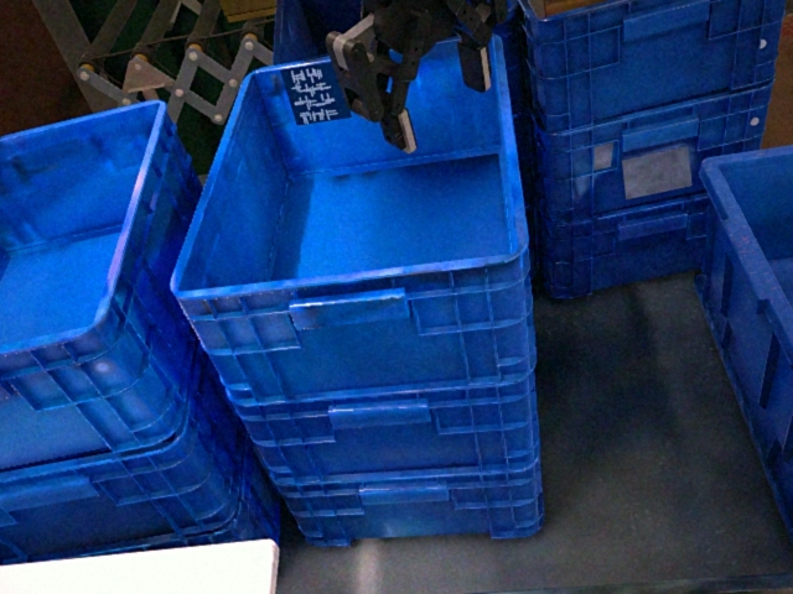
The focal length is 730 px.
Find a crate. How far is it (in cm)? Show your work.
Position in the image: (394, 500)
Opposite edges: (292, 514), (542, 495)
Size in pixels = √((542 − 292)² + (514 − 495)²) = 251 px
Actual size ≈ 31.0 cm
Depth = focal length × actual size / size in pixels = 730 × 31.0 / 251 = 90.2 cm
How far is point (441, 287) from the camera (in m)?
0.632
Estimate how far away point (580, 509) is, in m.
0.960
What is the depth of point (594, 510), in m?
0.955
